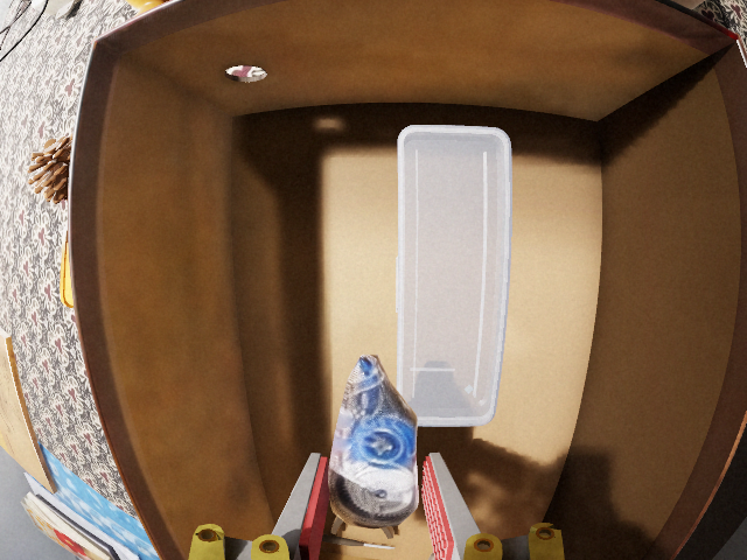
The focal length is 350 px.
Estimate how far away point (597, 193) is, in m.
0.153
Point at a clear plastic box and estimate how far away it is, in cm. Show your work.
Location: (467, 340)
Edge pixels: (395, 275), (510, 277)
Size in the image = sqrt((510 - 395)^2 + (277 - 275)^2) = 115 px
Actual size ≈ 5.0 cm
Distance from the camera = focal length * actual size / size in the image = 350 * 5.0 / 115 = 15.2 cm
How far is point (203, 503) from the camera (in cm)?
13.6
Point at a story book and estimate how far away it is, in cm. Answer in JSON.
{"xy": [84, 548], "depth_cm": 28.2}
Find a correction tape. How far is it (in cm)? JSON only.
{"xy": [364, 431], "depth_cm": 12.5}
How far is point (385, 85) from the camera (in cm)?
13.7
